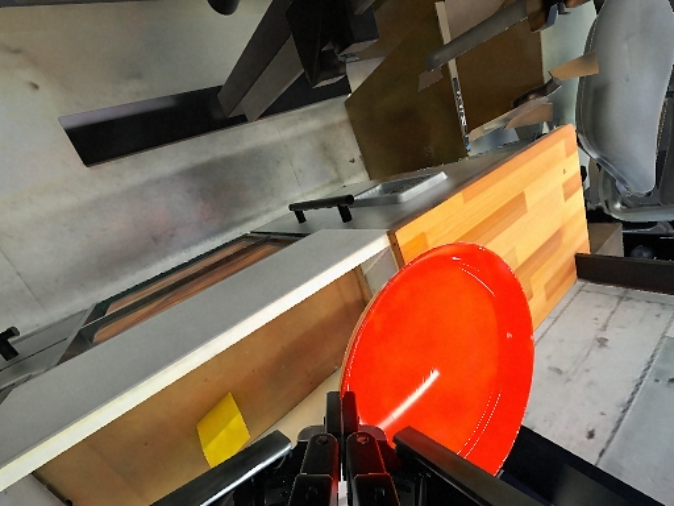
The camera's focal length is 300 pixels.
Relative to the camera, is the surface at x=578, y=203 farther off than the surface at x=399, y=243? Yes.
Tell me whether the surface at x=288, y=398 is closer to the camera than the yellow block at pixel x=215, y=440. No.
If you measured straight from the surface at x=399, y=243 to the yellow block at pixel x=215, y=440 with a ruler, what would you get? 9.3 in.
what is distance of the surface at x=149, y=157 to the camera 25.6 in.
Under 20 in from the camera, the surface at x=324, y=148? No.
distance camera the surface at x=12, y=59 20.9 in.
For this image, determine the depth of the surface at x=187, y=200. 27.4 in.
